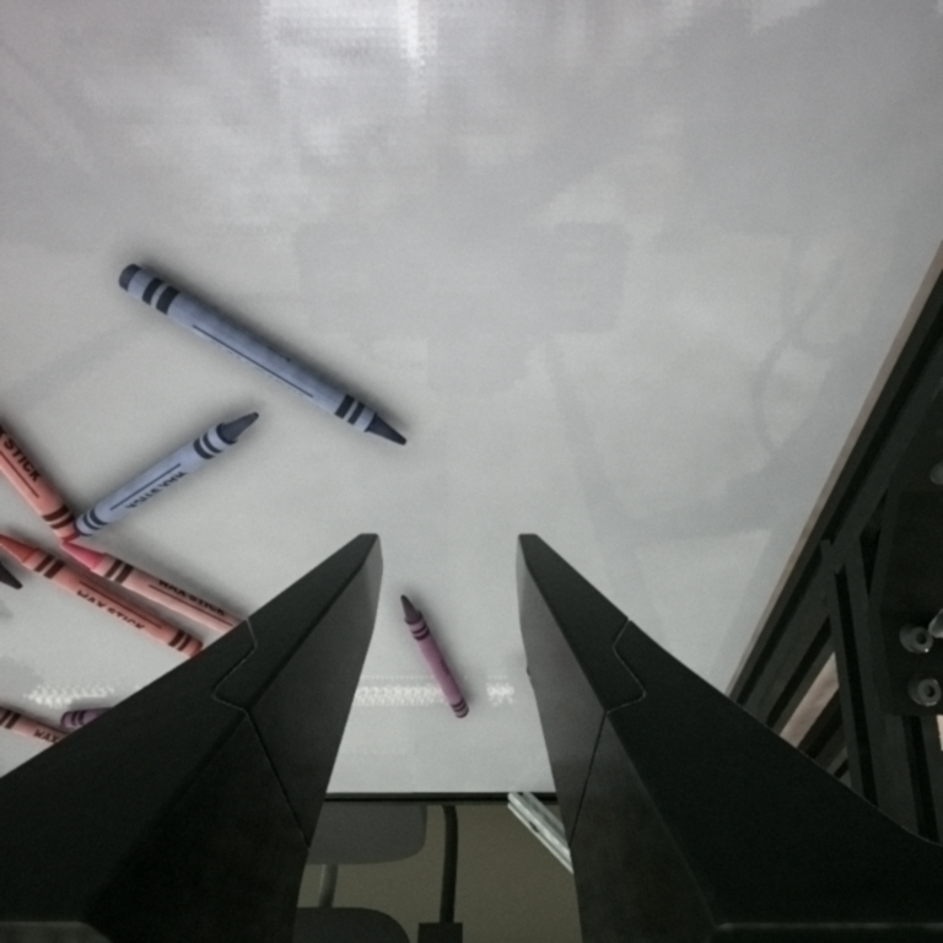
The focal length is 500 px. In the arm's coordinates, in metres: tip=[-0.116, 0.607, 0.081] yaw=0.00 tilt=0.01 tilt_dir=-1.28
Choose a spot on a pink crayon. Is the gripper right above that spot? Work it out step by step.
Pink crayon: pixel (129, 571)
Where the gripper would land: (456, 394)
Offset right in the picture ≈ -0.132 m
Offset up in the picture ≈ -0.074 m
Picture right, in the arm's axes = (cos(yaw), sin(yaw)) = (cos(0.00), sin(0.00)) = (1.000, 0.000)
Picture up, in the arm's axes = (-sin(yaw), cos(yaw)) = (0.000, 1.000)
Move = offset right · picture right + offset up · picture up = -0.132 · (1.000, 0.000) + (-0.074) · (0.000, 1.000) = (-0.132, -0.074) m
Goal = tip + move = (-0.116, 0.607) + (-0.132, -0.074) = (-0.248, 0.533) m
Length of the move = √((-0.132)² + (-0.074)²) = 0.151 m
Lined up (within 0.02 m)? 0.151 ≥ 0.02, so no
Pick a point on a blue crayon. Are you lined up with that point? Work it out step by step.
Blue crayon: pixel (215, 442)
Where the gripper would land: (456, 394)
Offset right in the picture ≈ -0.081 m
Offset up in the picture ≈ -0.014 m
Picture right, in the arm's axes = (cos(yaw), sin(yaw)) = (cos(0.00), sin(0.00)) = (1.000, 0.000)
Picture up, in the arm's axes = (-sin(yaw), cos(yaw)) = (0.000, 1.000)
Move = offset right · picture right + offset up · picture up = -0.081 · (1.000, 0.000) + (-0.014) · (0.000, 1.000) = (-0.081, -0.014) m
Goal = tip + move = (-0.116, 0.607) + (-0.081, -0.014) = (-0.197, 0.593) m
Length of the move = √((-0.081)² + (-0.014)²) = 0.082 m
Lined up (within 0.02 m)? 0.082 ≥ 0.02, so no
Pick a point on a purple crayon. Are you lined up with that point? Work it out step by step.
Purple crayon: pixel (442, 672)
Where the gripper would land: (456, 394)
Offset right in the picture ≈ -0.009 m
Offset up in the picture ≈ -0.143 m
Picture right, in the arm's axes = (cos(yaw), sin(yaw)) = (cos(0.00), sin(0.00)) = (1.000, 0.000)
Picture up, in the arm's axes = (-sin(yaw), cos(yaw)) = (0.000, 1.000)
Move = offset right · picture right + offset up · picture up = -0.009 · (1.000, 0.000) + (-0.143) · (0.000, 1.000) = (-0.009, -0.143) m
Goal = tip + move = (-0.116, 0.607) + (-0.009, -0.143) = (-0.125, 0.464) m
Length of the move = √((-0.009)² + (-0.143)²) = 0.143 m
Lined up (within 0.02 m)? 0.143 ≥ 0.02, so no
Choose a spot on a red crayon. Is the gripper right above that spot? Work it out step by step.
Red crayon: pixel (95, 589)
Where the gripper would land: (456, 394)
Offset right in the picture ≈ -0.155 m
Offset up in the picture ≈ -0.089 m
Picture right, in the arm's axes = (cos(yaw), sin(yaw)) = (cos(0.00), sin(0.00)) = (1.000, 0.000)
Picture up, in the arm's axes = (-sin(yaw), cos(yaw)) = (0.000, 1.000)
Move = offset right · picture right + offset up · picture up = -0.155 · (1.000, 0.000) + (-0.089) · (0.000, 1.000) = (-0.155, -0.089) m
Goal = tip + move = (-0.116, 0.607) + (-0.155, -0.089) = (-0.271, 0.518) m
Length of the move = √((-0.155)² + (-0.089)²) = 0.179 m
Lined up (within 0.02 m)? 0.179 ≥ 0.02, so no
